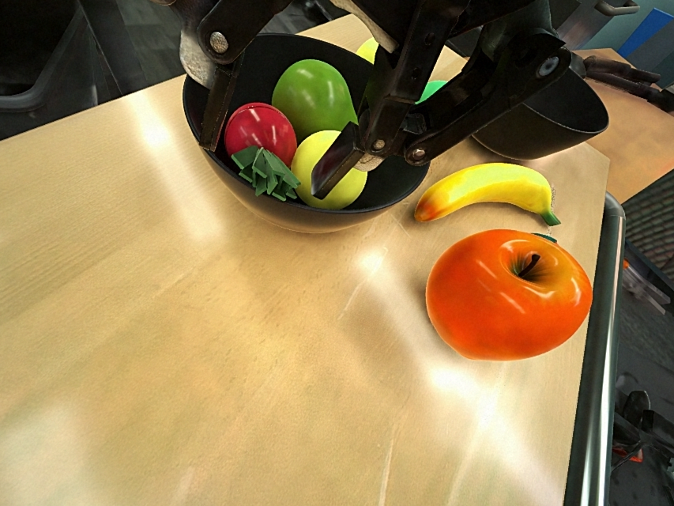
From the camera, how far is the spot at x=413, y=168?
about 0.195 metres
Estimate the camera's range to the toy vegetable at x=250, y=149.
about 0.139 metres
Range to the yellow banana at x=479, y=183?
about 0.239 metres
